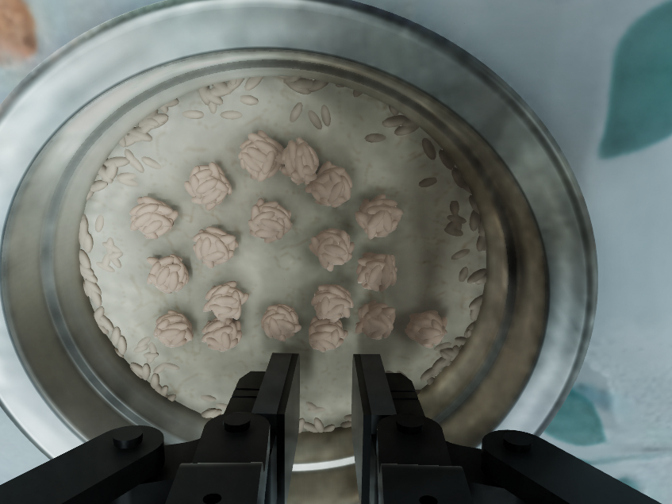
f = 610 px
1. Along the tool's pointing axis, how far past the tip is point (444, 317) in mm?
6 millimetres
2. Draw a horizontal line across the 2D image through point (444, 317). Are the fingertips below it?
yes
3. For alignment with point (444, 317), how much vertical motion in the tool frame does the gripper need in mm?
up: 19 millimetres
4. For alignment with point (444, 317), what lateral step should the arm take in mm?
right: 30 millimetres
